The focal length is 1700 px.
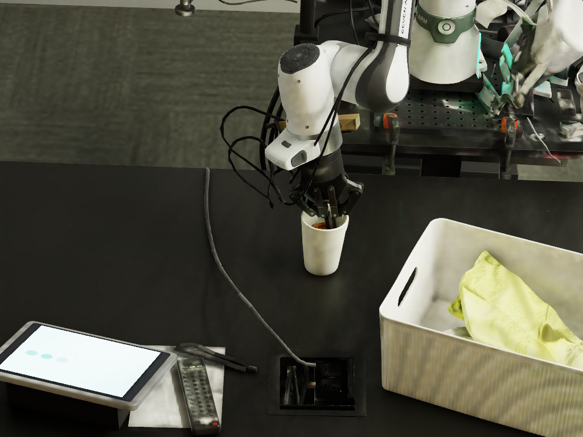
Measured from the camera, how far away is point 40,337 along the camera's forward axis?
2.75 meters

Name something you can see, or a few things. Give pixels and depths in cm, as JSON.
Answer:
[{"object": "tablet", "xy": [38, 361], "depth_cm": 267.8}, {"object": "dark grey strap", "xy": [249, 367], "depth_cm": 277.5}, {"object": "remote control", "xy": [189, 369], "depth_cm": 274.7}]

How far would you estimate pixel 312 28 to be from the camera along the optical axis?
359.6cm

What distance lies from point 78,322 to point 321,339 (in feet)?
1.35

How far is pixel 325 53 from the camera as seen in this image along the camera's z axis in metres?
2.80

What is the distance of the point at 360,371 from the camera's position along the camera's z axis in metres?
2.79

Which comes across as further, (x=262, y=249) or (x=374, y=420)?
(x=262, y=249)

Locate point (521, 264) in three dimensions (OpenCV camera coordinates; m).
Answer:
(0.385, 0.078, 2.846)

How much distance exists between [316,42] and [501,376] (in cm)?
117.7

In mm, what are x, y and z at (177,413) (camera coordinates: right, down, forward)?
(-180, 308, 2688)

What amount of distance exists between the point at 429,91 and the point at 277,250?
0.57 m

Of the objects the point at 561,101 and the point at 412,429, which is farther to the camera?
the point at 561,101

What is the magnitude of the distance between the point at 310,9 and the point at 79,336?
1.08 metres

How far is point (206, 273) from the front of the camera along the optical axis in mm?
2991

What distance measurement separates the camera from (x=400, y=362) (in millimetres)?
2694

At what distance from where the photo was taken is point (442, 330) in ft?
9.44

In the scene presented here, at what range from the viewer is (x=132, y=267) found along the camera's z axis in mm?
2999

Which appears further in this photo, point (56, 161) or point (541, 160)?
point (56, 161)
